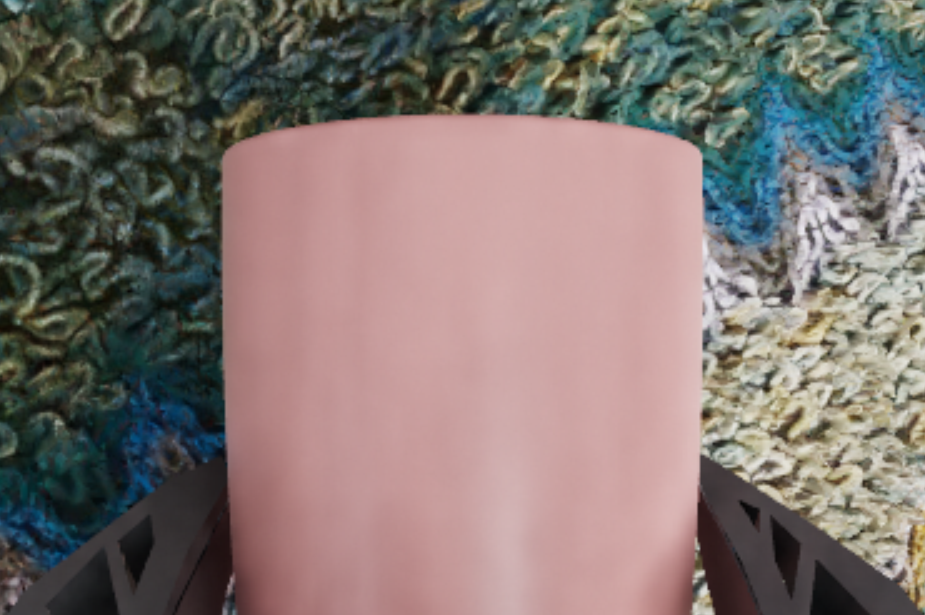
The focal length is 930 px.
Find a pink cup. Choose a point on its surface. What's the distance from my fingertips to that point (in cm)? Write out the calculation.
Where the fingertips would meet: at (462, 483), depth ≈ 14.0 cm
Pink cup: at (456, 563), depth ≈ 9.9 cm
Forward = object depth - fingertip depth = 9.9 - 14.0 = -4.1 cm
Right of the fingertips ≈ 0.0 cm
Down from the fingertips ≈ 0.4 cm
Total distance = √(forward² + right² + down²) = √((-4.1)² + 0.0² + 0.4²) = 4.1 cm
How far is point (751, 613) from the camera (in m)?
0.11
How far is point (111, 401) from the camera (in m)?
0.17
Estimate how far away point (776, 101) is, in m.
0.22
